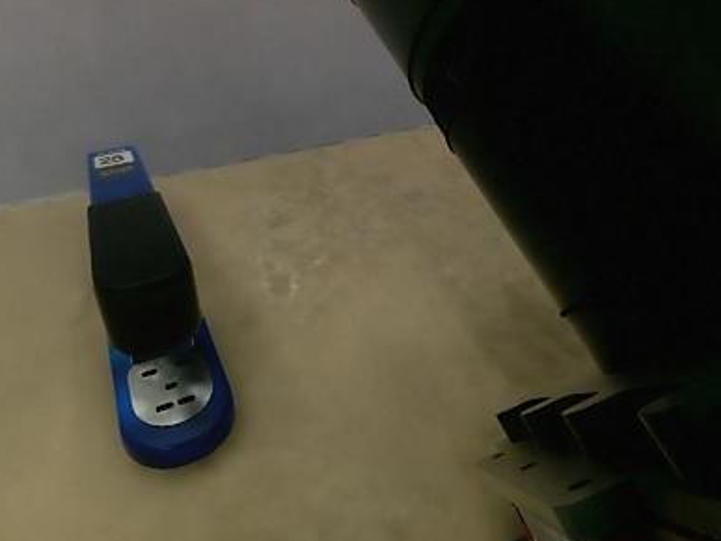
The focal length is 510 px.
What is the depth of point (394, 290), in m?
0.207
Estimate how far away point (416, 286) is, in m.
0.208
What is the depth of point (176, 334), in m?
0.128
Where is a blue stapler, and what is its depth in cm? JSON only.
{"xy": [185, 413], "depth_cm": 14.9}
